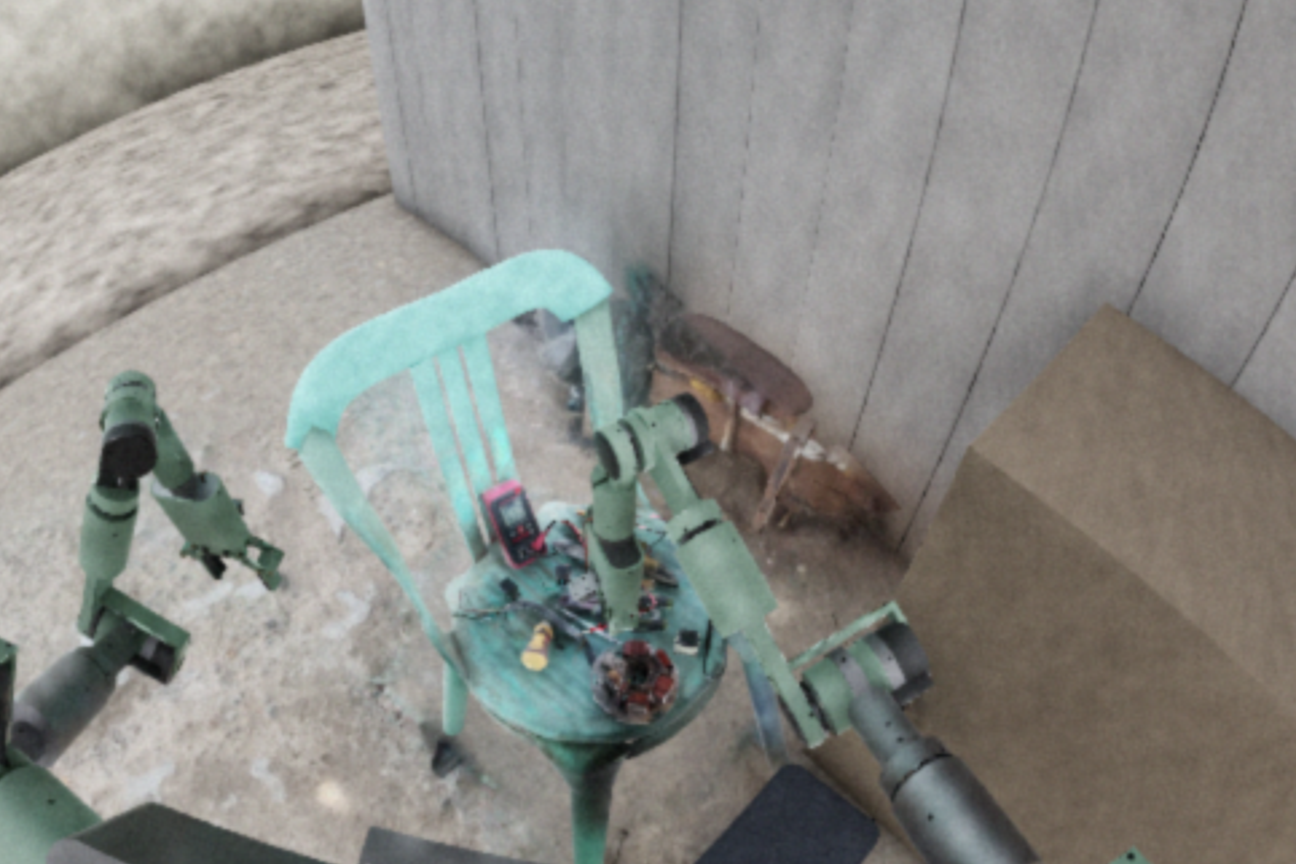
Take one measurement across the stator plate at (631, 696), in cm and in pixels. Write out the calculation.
Actual span ≈ 11.4 cm
Edge pixels: (634, 639), (634, 724)
Span in the image = 724 − 639 = 85 px
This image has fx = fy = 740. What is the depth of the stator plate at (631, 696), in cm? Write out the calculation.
Depth = focal length × actual span / span in the image = 740 × 11.4 / 85 = 99.2 cm
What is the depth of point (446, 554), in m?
1.672
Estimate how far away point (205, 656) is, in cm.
149.0
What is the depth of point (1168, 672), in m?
0.603
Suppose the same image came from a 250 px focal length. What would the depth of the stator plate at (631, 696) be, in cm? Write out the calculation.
Depth = focal length × actual span / span in the image = 250 × 11.4 / 85 = 33.5 cm
